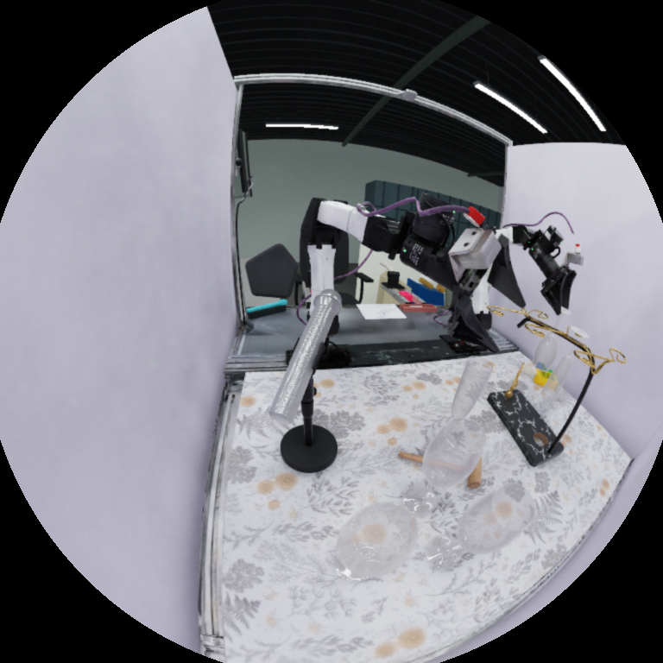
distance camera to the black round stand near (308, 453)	41.3 cm.
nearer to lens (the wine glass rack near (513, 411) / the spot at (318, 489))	The spot at (318, 489).
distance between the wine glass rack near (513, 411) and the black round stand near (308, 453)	54.8 cm.
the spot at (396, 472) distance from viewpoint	39.7 cm.
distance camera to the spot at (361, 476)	39.0 cm.
